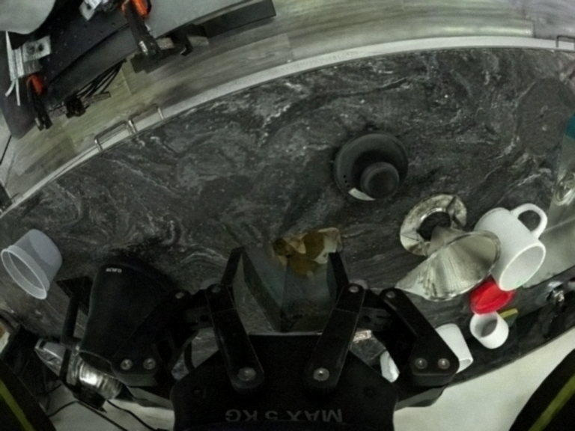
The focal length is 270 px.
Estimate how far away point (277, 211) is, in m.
0.315
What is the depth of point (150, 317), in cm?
10.9
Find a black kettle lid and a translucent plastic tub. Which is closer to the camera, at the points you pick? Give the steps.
Black kettle lid: at (371, 161), depth ≈ 25.7 cm
Translucent plastic tub: at (35, 264), depth ≈ 30.4 cm
Comparison: 25.7 < 30.4
Answer: black kettle lid
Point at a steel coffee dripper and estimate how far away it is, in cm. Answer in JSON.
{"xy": [451, 254], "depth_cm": 29.8}
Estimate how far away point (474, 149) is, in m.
0.261
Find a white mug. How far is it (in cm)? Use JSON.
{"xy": [510, 267], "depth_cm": 29.0}
